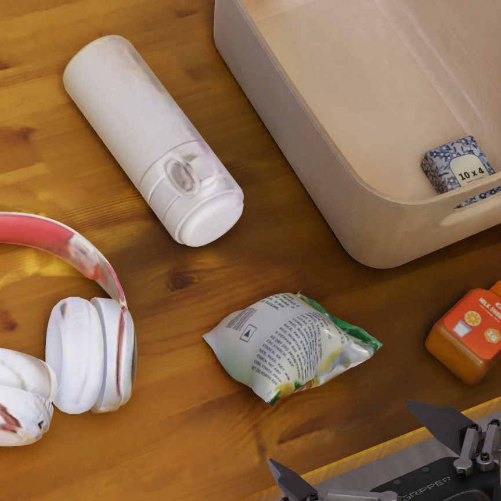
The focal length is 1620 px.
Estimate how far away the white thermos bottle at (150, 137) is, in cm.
130.7
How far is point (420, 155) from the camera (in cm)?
136.2
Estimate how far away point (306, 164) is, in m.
1.29
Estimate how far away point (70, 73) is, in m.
1.30
